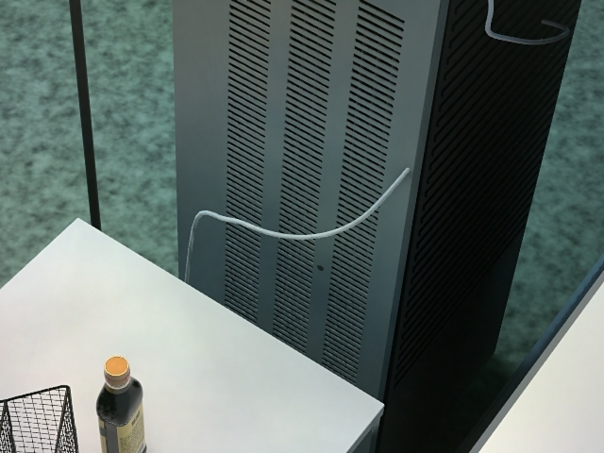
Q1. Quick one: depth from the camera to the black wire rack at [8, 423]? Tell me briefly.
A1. Estimated at 2.02 meters.

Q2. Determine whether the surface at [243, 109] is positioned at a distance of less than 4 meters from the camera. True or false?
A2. true

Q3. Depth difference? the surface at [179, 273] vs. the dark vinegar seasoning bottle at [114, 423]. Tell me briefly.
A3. Approximately 0.70 meters.

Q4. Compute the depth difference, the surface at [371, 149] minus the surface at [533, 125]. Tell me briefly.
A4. Roughly -0.40 meters.

